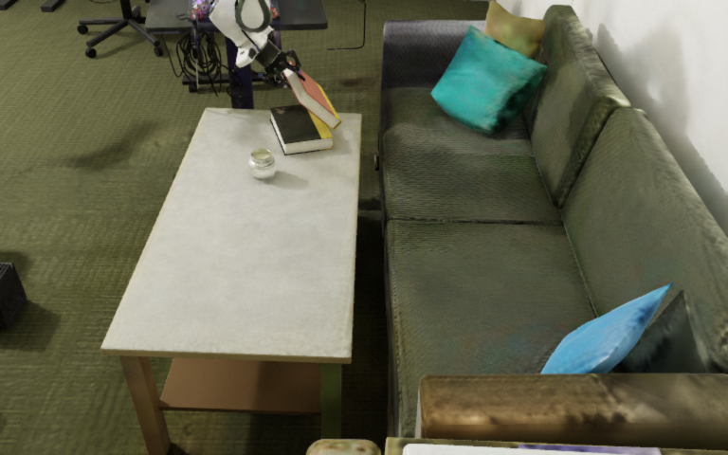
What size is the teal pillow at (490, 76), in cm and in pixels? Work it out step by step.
Real size ≈ 30.3 cm
Edge pixels: (463, 125), (508, 47)
Apparent size = √((508 - 463)² + (125 - 47)²) = 90 px
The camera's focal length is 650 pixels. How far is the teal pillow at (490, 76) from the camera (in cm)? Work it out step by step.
Distance from the camera = focal length · real size / apparent size = 650 · 30.3 / 90 = 218.8 cm
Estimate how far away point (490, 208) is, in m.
1.99
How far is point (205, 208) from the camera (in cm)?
183.7
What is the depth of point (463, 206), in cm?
199.4
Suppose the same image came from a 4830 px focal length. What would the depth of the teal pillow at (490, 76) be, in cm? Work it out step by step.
Distance from the camera = focal length · real size / apparent size = 4830 · 30.3 / 90 = 1626.1 cm
